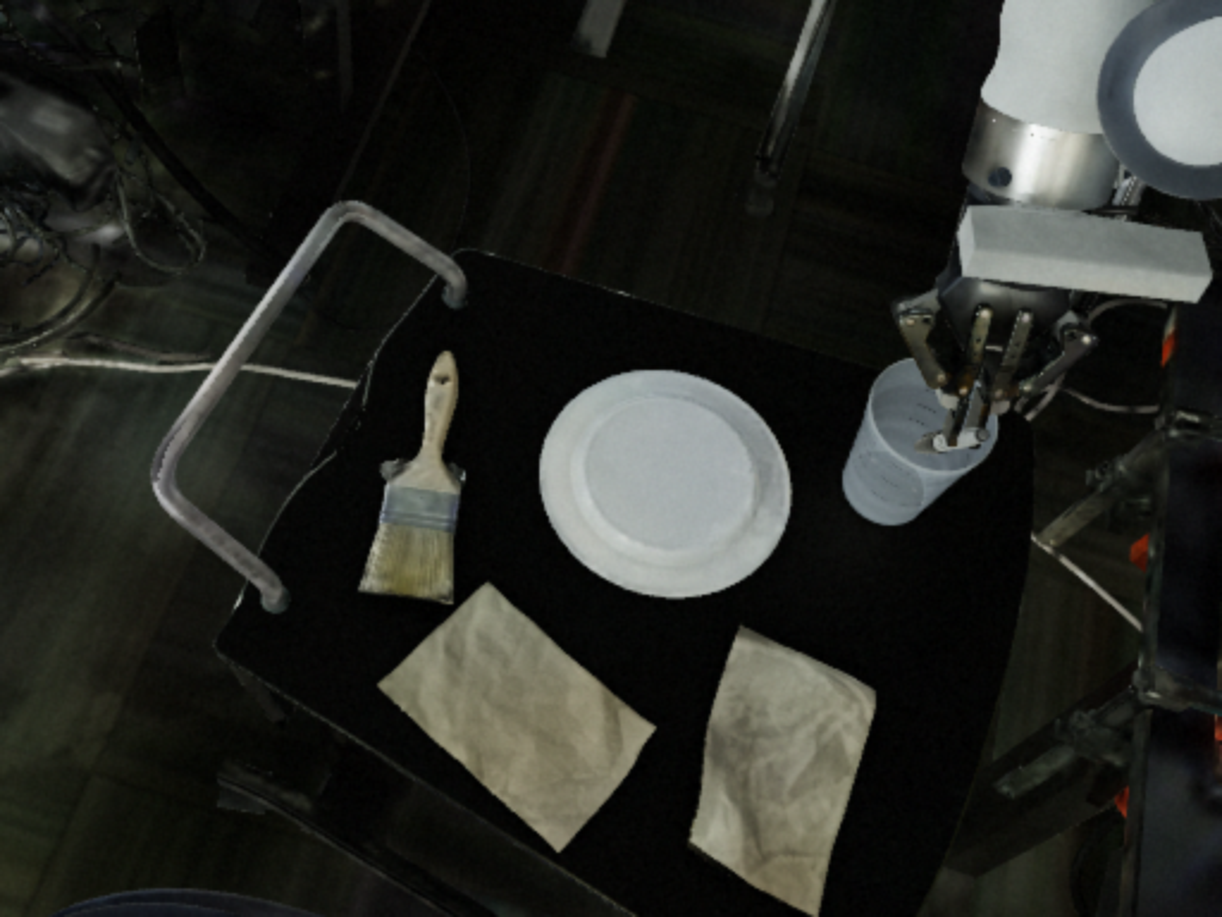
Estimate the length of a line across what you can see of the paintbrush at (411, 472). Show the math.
Physical span ≈ 6.1 cm
Opposite edges: (382, 468), (465, 480)
Span in pixels = √((465 - 382)² + (480 - 468)²) = 84 px
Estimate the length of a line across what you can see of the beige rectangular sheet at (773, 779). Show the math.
Physical span ≈ 16.5 cm
Opposite edges: (744, 885), (807, 656)
Span in pixels = √((807 - 744)² + (885 - 656)²) = 238 px
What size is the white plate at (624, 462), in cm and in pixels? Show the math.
Physical span ≈ 19.1 cm
Opposite edges: (539, 483), (790, 483)
Span in pixels = 790 - 539 = 251 px
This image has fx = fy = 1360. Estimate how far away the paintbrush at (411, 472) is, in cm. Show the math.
Distance from the camera = focal length × physical span / span in pixels = 1360 × 6.1 / 84 = 98.8 cm
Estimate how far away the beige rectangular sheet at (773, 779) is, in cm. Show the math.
Distance from the camera = focal length × physical span / span in pixels = 1360 × 16.5 / 238 = 94.3 cm
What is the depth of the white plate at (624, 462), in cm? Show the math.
Distance from the camera = focal length × physical span / span in pixels = 1360 × 19.1 / 251 = 103.5 cm
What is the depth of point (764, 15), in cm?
225.0
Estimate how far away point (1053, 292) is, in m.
0.844
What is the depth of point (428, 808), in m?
1.576
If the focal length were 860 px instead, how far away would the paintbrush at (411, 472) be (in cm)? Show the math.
Distance from the camera = focal length × physical span / span in pixels = 860 × 6.1 / 84 = 62.5 cm
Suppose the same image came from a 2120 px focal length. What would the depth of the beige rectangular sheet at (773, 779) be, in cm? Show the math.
Distance from the camera = focal length × physical span / span in pixels = 2120 × 16.5 / 238 = 147.0 cm
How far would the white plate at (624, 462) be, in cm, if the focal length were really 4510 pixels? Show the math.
Distance from the camera = focal length × physical span / span in pixels = 4510 × 19.1 / 251 = 343.2 cm
